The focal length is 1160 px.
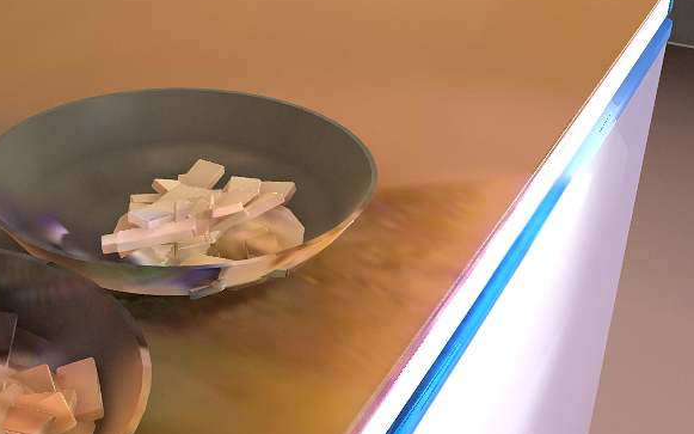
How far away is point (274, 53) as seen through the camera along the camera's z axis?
1.048 meters

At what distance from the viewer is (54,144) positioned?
788 mm

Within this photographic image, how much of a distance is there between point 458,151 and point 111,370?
394 mm

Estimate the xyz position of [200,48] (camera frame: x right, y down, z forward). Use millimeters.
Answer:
(-133, -153, 1050)

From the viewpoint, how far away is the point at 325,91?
0.976m

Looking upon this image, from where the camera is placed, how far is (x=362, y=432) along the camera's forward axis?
1.989ft

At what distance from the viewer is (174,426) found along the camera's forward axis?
0.587 m

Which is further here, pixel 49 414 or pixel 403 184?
pixel 403 184

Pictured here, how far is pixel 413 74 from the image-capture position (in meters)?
1.019

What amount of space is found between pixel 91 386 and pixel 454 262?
26.8 centimetres

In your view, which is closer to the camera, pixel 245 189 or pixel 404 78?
pixel 245 189

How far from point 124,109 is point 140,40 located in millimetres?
253

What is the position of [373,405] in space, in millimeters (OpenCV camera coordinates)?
(14, 101, 620)

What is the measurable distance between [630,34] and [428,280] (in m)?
0.527

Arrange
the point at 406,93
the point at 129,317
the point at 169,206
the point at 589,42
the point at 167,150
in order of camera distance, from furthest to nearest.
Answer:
the point at 589,42 > the point at 406,93 > the point at 167,150 > the point at 169,206 > the point at 129,317

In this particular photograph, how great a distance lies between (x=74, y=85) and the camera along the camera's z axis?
96.1 centimetres

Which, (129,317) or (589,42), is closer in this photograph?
(129,317)

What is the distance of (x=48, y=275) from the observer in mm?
619

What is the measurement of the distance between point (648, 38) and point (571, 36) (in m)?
0.135

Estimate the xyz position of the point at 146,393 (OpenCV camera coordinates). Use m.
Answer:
(-0.092, 0.081, 0.530)

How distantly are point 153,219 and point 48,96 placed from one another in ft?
0.979

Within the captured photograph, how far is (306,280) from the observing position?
71.5 centimetres

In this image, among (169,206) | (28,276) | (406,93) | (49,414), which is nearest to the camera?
(49,414)
